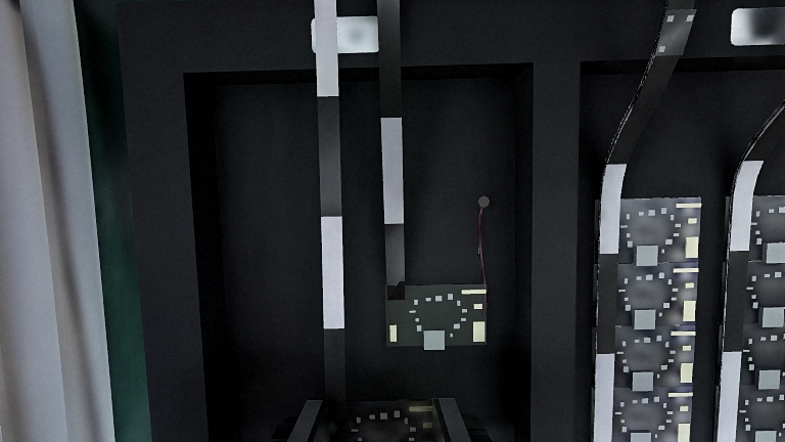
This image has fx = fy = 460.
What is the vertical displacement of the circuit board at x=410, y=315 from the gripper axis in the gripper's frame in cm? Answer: up 3.3
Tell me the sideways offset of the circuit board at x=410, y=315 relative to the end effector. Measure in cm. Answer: right 1.0
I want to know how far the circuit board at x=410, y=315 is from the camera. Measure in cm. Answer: 16.3
